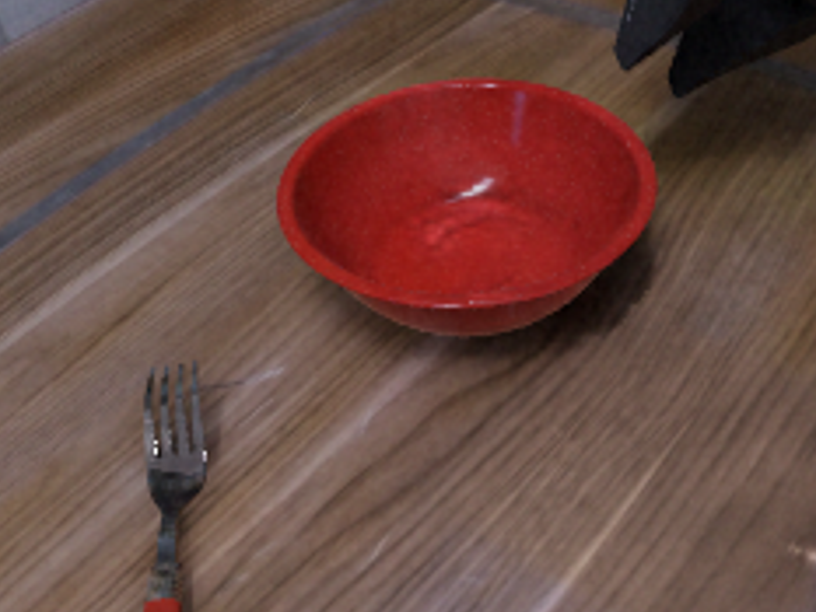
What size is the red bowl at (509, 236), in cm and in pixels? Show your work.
Real size ≈ 15.5 cm
Edge pixels: (277, 206), (654, 206)
Size in pixels = 654 - 277 = 377 px
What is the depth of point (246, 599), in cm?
30.0
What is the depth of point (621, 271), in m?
0.398
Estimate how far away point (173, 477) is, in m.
0.341
